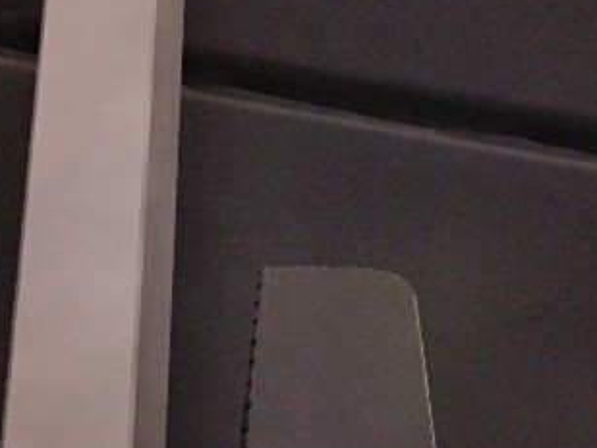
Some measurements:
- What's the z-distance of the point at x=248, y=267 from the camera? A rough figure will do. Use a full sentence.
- The point at x=248, y=267 appears at a camera distance of 20 cm.
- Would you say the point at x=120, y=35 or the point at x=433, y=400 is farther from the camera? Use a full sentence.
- In this photo, of the point at x=120, y=35 and the point at x=433, y=400, the more distant one is the point at x=433, y=400.
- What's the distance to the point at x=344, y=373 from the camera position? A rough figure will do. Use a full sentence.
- From where the picture was taken, the point at x=344, y=373 is about 7 cm away.
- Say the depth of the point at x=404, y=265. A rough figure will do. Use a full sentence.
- From the viewpoint of this photo, the point at x=404, y=265 is 20 cm away.
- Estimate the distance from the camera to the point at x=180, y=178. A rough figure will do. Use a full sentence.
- The z-distance from the camera to the point at x=180, y=178 is 20 cm.
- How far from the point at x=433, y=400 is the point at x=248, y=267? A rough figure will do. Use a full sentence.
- The estimated distance from the point at x=433, y=400 to the point at x=248, y=267 is 3 cm.
